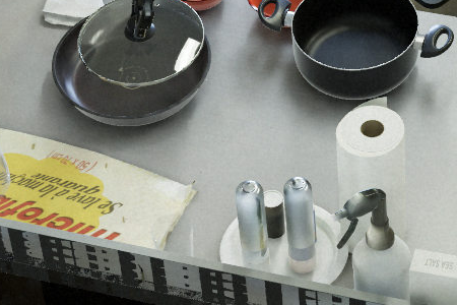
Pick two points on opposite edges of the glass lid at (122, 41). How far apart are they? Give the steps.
Real size ≈ 24.7 cm
Endpoints: (77, 43), (204, 38)
Apparent size = √((204 - 77)² + (43 - 38)²) = 127 px
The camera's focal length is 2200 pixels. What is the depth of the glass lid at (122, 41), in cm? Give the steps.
Depth = focal length × real size / apparent size = 2200 × 24.7 / 127 = 427.9 cm
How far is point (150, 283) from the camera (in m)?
3.970
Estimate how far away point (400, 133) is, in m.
3.782
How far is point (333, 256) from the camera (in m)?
3.963
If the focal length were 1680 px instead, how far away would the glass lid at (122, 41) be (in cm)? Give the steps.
Depth = focal length × real size / apparent size = 1680 × 24.7 / 127 = 326.7 cm
